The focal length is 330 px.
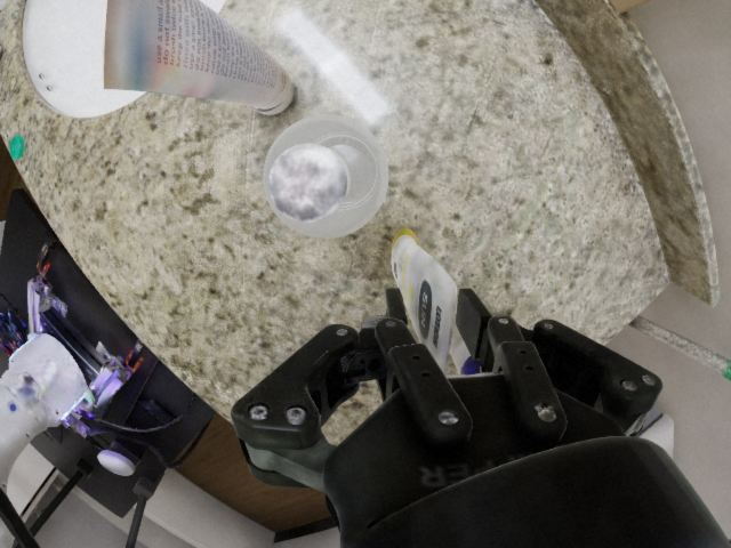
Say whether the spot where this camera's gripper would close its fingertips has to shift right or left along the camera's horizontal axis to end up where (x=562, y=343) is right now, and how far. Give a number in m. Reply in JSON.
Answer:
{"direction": "right", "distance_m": 0.041}

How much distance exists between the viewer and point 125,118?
0.788 feet

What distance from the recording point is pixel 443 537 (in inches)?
1.25

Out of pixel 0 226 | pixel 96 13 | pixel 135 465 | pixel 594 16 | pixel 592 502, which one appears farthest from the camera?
pixel 0 226

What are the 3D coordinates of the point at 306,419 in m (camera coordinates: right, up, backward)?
(-0.015, -0.036, -0.076)

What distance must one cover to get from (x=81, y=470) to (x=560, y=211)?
123.9 cm

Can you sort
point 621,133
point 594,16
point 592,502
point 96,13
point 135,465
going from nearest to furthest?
point 592,502 → point 594,16 → point 621,133 → point 96,13 → point 135,465

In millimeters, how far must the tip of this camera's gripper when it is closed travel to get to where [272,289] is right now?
175

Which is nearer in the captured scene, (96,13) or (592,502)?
(592,502)

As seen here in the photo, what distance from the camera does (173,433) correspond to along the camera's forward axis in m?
0.535

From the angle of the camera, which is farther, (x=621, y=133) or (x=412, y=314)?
(x=621, y=133)

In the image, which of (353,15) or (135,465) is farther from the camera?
(135,465)

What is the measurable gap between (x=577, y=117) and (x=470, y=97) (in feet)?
0.357

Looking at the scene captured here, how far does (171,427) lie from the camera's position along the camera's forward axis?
529mm

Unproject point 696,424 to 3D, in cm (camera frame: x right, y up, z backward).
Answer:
(64.5, -29.3, -36.8)

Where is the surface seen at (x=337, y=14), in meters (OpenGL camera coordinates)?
(-0.023, 0.215, -0.216)

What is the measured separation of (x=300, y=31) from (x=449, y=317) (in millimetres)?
252

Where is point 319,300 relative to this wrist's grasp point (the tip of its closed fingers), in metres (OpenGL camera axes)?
(-0.075, -0.009, -0.132)

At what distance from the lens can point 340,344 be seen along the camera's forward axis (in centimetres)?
11.2

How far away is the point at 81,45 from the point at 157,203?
1.169ft

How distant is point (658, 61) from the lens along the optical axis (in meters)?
0.146

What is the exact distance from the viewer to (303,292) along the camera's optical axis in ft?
0.987

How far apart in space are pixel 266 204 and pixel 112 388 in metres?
0.462

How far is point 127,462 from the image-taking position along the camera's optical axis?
0.471m

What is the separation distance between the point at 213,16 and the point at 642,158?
360 mm

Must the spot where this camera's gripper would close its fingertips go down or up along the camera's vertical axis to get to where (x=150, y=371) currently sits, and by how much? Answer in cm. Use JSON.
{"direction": "down", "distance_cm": 15.0}

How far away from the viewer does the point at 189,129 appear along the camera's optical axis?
0.248 m
